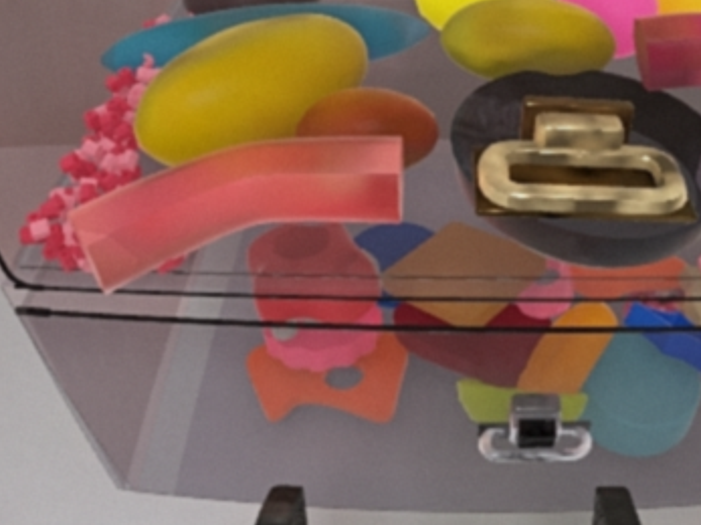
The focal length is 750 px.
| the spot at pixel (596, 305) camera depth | 30.2 centimeters |
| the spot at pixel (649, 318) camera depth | 29.6 centimeters |
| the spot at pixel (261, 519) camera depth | 16.2 centimeters |
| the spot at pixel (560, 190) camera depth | 13.8 centimeters |
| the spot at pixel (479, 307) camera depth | 30.4 centimeters |
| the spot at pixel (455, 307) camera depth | 30.8 centimeters |
